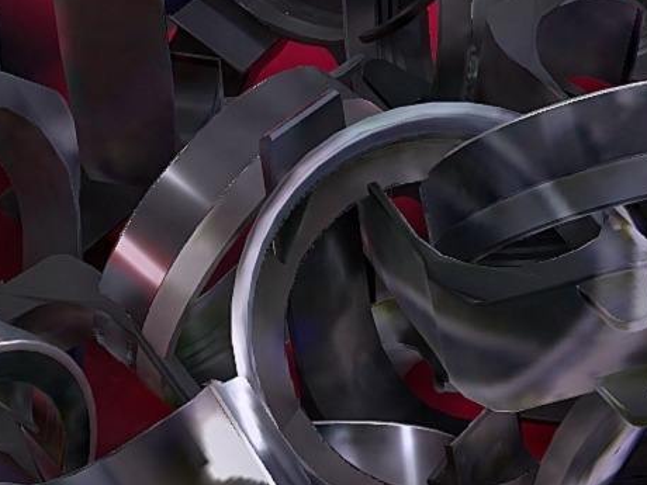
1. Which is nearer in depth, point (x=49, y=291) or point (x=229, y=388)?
point (x=229, y=388)
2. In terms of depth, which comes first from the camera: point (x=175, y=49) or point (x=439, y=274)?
point (x=439, y=274)
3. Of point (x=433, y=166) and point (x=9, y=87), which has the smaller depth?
point (x=433, y=166)
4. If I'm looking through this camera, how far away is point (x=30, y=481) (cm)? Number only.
37.9
